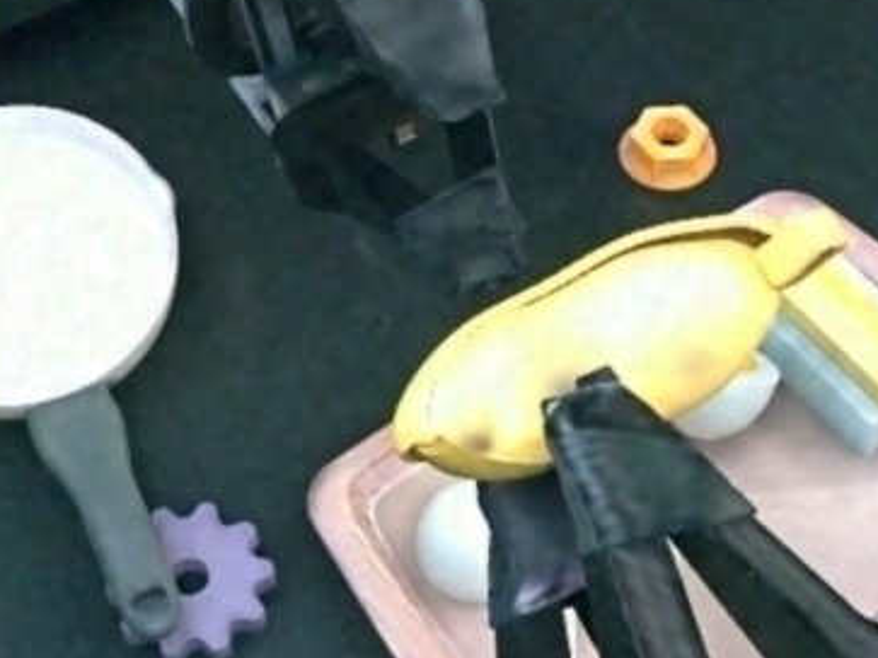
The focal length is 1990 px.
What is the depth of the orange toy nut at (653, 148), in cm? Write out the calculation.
Physical size ≈ 3.4 cm
Edge pixels: (619, 148), (715, 148)
Size in pixels = 715 − 619 = 96 px
Distance = focal length × physical size ÷ size in pixels = 1990 × 3.4 ÷ 96 = 70.5 cm
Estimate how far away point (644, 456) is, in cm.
33.5
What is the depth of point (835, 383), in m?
0.633
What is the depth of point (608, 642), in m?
0.322
